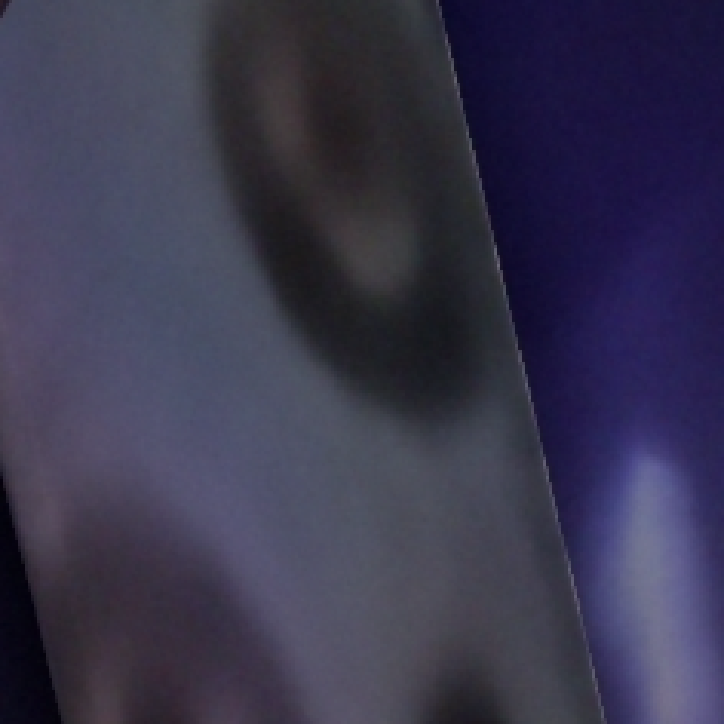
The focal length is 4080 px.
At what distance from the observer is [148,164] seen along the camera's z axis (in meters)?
0.40

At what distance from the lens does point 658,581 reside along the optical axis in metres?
0.41

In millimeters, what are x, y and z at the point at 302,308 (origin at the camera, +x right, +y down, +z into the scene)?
(-6, -5, 397)

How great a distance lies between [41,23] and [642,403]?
0.237 feet

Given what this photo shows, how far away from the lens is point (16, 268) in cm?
39.5

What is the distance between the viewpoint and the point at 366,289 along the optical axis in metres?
0.40

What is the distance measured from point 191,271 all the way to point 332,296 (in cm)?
1.4

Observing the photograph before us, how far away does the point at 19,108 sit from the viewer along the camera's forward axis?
0.40 meters

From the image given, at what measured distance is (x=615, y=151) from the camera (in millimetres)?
422

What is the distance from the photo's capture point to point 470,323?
0.40 metres

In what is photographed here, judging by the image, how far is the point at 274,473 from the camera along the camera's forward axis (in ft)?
1.29

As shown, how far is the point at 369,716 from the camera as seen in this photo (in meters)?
0.39

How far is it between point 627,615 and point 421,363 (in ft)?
0.12

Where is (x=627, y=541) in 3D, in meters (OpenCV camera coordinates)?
(0.027, 0.018, 0.412)

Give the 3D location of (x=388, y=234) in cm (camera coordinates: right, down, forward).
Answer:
(0.3, -1.2, 40.0)

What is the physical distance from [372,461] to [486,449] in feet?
0.04

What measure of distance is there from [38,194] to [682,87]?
7.1cm
